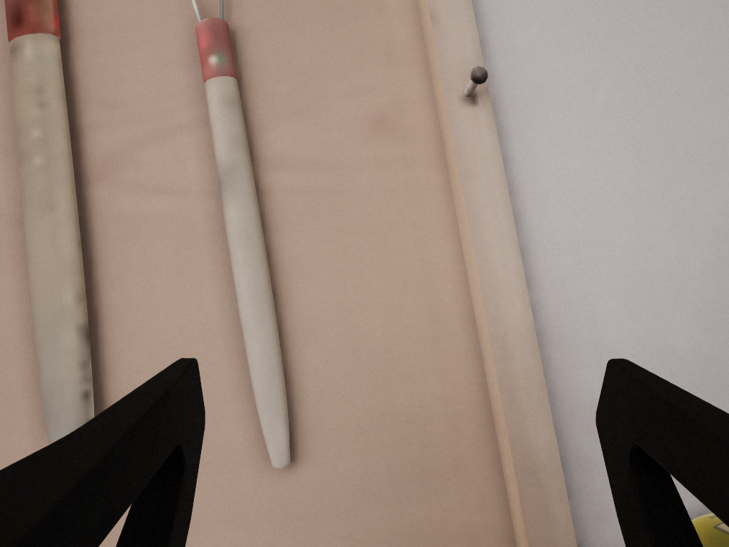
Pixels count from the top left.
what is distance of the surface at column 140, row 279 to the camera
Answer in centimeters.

29.8 cm

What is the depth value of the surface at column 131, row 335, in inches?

11.6 in

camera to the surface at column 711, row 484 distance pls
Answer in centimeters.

8.5 cm

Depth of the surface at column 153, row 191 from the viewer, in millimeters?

301 mm

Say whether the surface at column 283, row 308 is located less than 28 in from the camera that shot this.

yes

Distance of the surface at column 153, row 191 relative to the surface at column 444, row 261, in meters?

0.132 m

